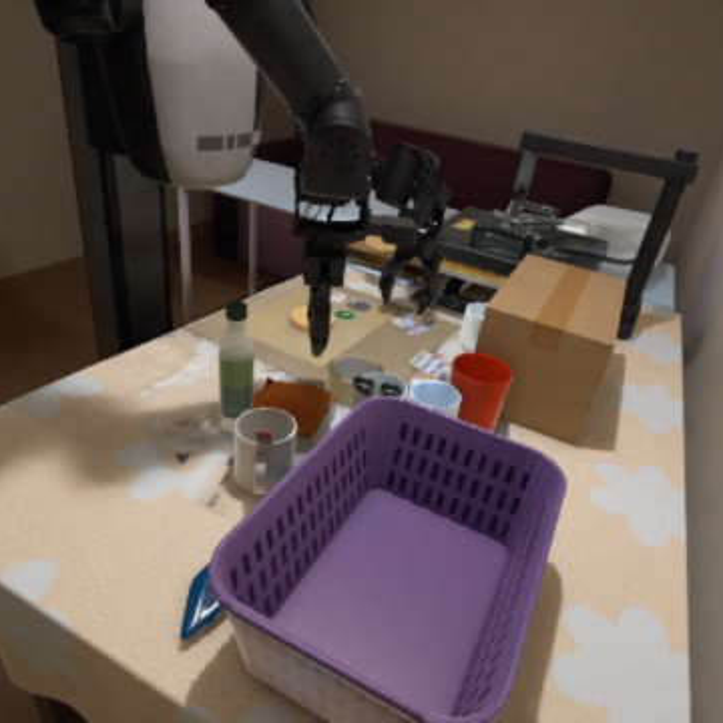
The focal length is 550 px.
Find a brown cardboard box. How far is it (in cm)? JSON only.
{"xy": [547, 324], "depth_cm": 84.0}
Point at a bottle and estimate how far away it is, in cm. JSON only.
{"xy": [239, 358], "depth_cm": 74.8}
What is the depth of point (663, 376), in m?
1.17
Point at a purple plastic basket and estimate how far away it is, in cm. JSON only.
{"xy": [404, 543], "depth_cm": 67.4}
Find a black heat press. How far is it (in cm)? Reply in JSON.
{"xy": [487, 256], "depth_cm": 124.6}
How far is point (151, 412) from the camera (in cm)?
82.9
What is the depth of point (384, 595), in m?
0.61
